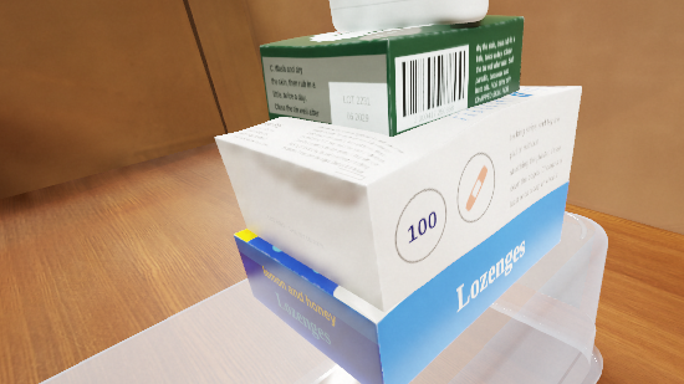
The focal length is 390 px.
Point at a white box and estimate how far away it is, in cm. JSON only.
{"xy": [352, 211], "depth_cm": 8.8}
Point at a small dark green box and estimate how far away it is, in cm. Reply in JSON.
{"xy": [409, 73], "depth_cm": 9.6}
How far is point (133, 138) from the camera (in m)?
0.714
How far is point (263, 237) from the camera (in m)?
0.139
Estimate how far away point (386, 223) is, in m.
0.088
